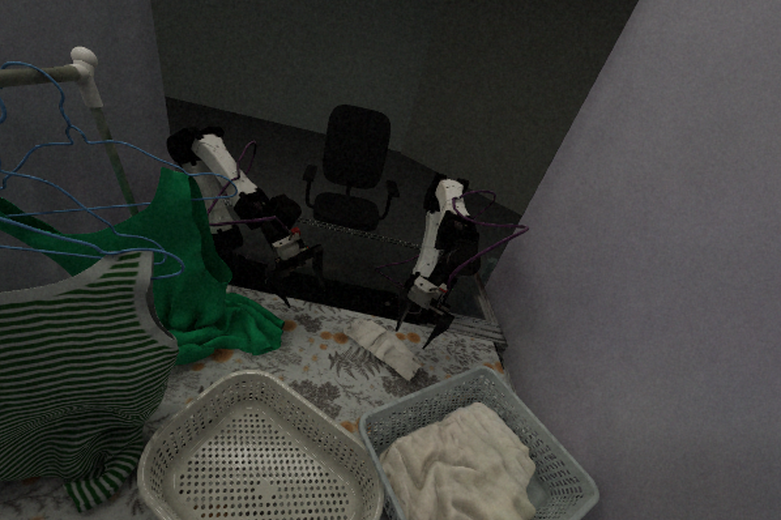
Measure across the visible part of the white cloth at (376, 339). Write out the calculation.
Physical size ≈ 20.5 cm
Edges: (354, 322), (416, 370)
Size in the image = √((416 - 354)² + (370 - 322)²) = 78 px
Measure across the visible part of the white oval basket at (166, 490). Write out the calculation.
Physical size ≈ 34.9 cm
Edges: (142, 454), (367, 454)
Size in the image = 367 - 142 = 225 px
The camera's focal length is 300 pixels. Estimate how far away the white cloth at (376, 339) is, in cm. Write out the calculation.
Distance from the camera = focal length · physical size / size in the image = 300 · 20.5 / 78 = 78.8 cm
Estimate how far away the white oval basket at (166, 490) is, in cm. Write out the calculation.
Distance from the camera = focal length · physical size / size in the image = 300 · 34.9 / 225 = 46.5 cm
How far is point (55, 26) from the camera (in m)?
0.61
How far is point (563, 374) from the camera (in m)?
0.69
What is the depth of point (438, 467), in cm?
53.9
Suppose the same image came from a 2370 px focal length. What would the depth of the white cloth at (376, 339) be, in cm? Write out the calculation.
Distance from the camera = focal length · physical size / size in the image = 2370 · 20.5 / 78 = 622.9 cm
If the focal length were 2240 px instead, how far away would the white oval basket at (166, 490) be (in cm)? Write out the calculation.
Distance from the camera = focal length · physical size / size in the image = 2240 · 34.9 / 225 = 347.4 cm
